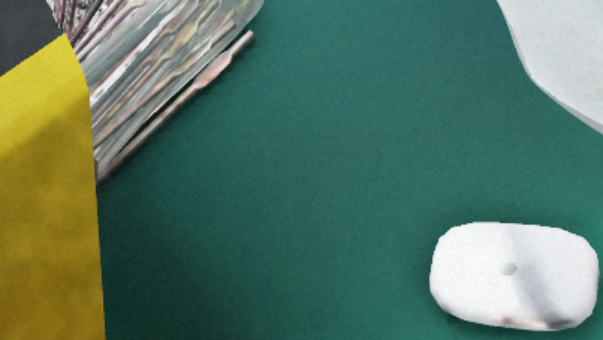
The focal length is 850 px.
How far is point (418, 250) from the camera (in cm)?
20.6
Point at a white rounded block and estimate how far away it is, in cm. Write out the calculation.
Pixel: (473, 288)
Opposite edges: (431, 267), (598, 284)
Apparent size = sqrt((598 - 431)^2 + (284 - 267)^2) = 168 px
True size: about 3.4 cm
Distance = focal length * true size / apparent size = 850 * 3.4 / 168 = 17.2 cm
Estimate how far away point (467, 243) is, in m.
0.190
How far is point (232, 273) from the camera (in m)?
0.227
